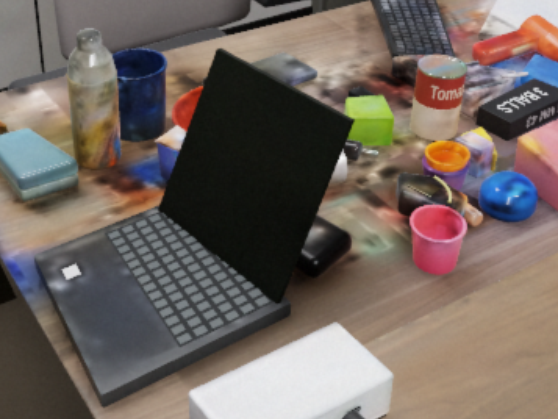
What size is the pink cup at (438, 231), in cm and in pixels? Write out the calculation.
Real size ≈ 8.0 cm
Edge pixels: (438, 205), (438, 274)
Size in the image = 274 - 205 = 69 px
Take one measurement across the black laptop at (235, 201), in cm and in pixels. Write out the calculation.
Real size ≈ 36.2 cm
Edge pixels: (85, 371), (323, 103)
Size in the image = sqrt((323 - 85)^2 + (371 - 103)^2) = 358 px
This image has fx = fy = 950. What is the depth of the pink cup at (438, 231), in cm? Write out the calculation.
Depth = focal length * real size / size in the image = 950 * 8.0 / 69 = 110.1 cm
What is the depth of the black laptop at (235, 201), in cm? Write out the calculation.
Depth = focal length * real size / size in the image = 950 * 36.2 / 358 = 96.1 cm
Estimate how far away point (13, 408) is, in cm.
185.6
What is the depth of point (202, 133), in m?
1.105
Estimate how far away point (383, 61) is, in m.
1.510
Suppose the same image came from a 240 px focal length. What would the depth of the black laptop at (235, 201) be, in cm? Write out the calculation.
Depth = focal length * real size / size in the image = 240 * 36.2 / 358 = 24.3 cm
